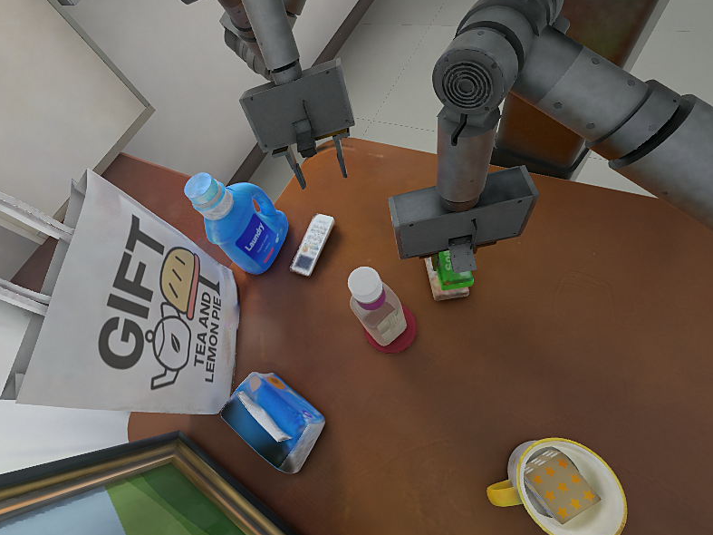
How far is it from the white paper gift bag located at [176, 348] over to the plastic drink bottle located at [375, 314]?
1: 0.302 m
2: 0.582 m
1
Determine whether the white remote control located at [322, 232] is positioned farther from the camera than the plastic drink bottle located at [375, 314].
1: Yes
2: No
1
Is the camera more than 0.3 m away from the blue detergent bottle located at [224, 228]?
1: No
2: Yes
2
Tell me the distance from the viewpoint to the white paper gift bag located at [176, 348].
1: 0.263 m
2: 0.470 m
2
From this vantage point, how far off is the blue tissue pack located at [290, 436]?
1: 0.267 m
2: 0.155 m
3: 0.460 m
3
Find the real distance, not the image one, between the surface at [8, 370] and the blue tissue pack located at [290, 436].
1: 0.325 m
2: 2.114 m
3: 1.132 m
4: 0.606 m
4
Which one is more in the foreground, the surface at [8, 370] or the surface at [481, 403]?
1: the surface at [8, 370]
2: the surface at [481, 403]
2
